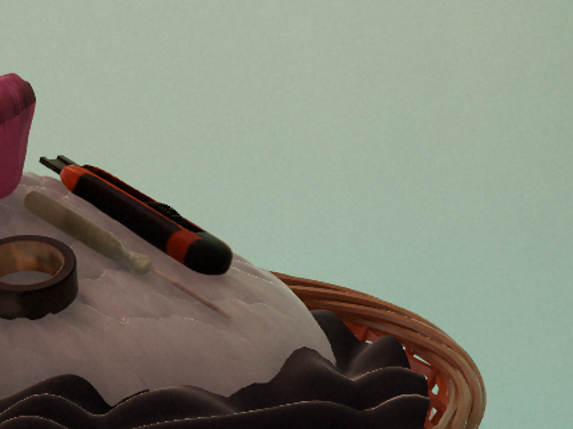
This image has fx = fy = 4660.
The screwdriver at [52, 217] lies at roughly 2.49 m from the camera.
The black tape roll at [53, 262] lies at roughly 2.44 m from the camera.
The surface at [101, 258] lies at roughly 2.47 m from the camera.
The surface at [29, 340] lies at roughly 2.40 m from the camera.
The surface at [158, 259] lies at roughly 2.48 m from the camera.
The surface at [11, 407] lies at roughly 2.34 m from the camera.
